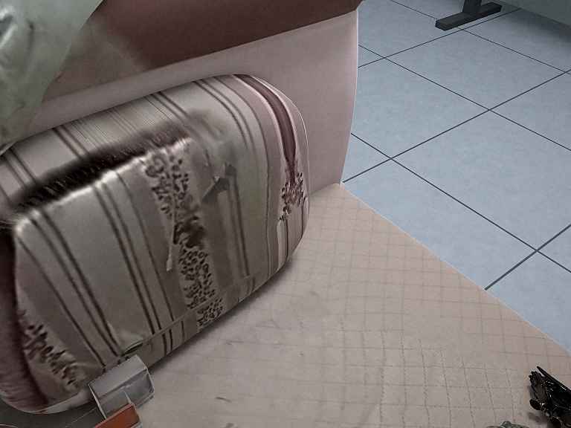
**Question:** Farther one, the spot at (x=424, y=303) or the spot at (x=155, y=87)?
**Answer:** spot at (x=424, y=303)

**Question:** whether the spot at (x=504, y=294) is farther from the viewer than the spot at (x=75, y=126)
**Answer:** Yes

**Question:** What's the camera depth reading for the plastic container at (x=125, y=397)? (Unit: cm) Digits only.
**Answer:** 79.2

